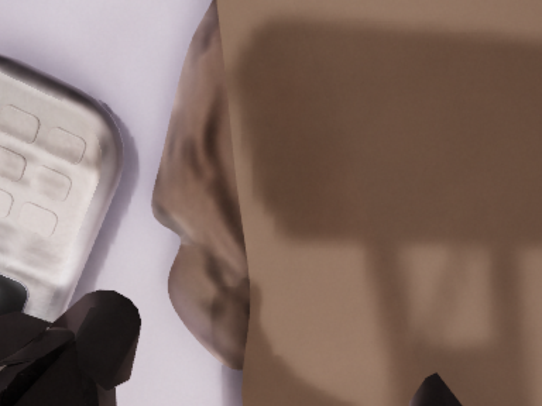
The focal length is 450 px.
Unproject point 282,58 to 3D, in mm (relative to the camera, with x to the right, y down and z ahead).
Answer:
(3, -31, 97)

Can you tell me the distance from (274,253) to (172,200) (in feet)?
0.095

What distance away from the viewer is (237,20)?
0.096 meters

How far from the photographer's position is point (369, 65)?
0.098 metres

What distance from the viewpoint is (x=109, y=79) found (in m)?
0.112

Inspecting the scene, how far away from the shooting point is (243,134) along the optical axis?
0.339 feet

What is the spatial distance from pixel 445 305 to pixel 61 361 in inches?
3.58

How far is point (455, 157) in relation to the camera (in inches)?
4.13

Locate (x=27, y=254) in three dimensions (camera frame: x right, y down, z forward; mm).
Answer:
(-60, 13, 114)

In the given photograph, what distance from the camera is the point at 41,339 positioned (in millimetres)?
57

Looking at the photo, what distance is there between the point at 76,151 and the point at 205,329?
5.8 centimetres

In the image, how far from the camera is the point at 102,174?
0.355ft

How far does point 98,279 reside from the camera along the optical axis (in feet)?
0.415

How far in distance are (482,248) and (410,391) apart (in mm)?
43

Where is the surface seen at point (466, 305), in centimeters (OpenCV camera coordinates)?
(5.0, 2.6, 11.4)

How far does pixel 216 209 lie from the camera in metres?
0.114

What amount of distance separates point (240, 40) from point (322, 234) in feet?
0.157
